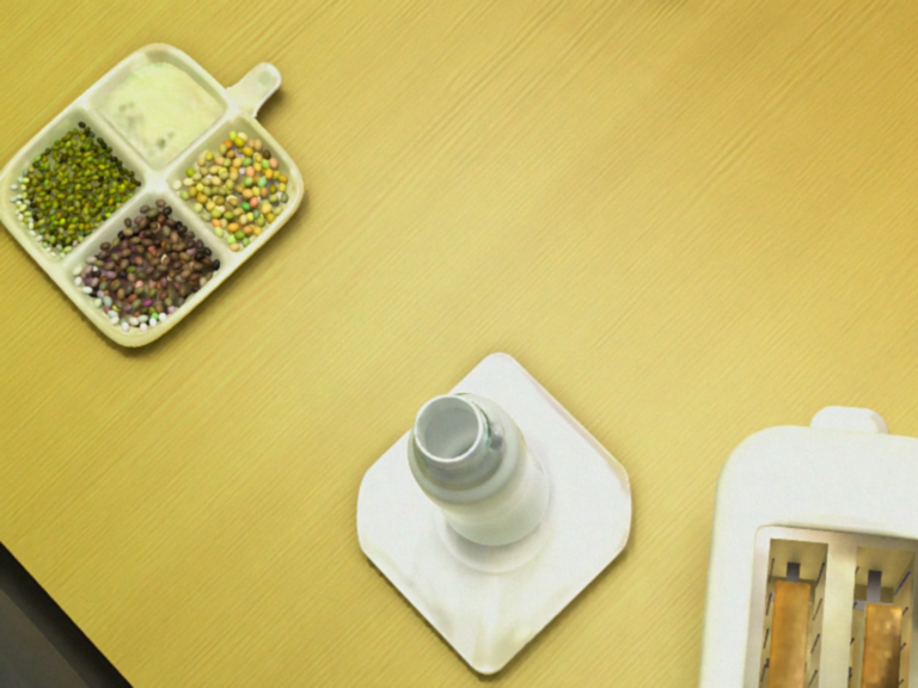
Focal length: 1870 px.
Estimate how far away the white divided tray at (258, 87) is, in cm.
118.2
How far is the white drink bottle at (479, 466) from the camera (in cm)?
98.5
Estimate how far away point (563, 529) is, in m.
1.10
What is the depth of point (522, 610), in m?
1.09
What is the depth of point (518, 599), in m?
1.10
